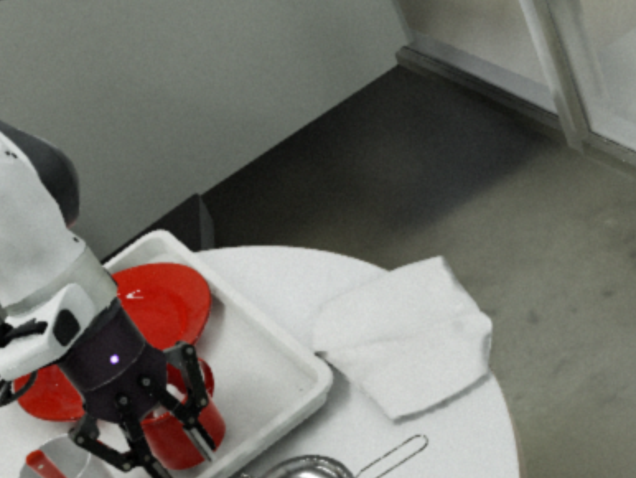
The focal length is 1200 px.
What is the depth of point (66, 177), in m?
1.09
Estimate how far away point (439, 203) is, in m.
2.64
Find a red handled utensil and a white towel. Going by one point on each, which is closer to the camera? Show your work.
Red handled utensil: pixel (45, 467), depth: about 105.4 cm
White towel: pixel (434, 328), depth: about 118.1 cm
Compare the depths: 105.4 < 118.1
Closer to the camera: red handled utensil
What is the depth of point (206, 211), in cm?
296.4
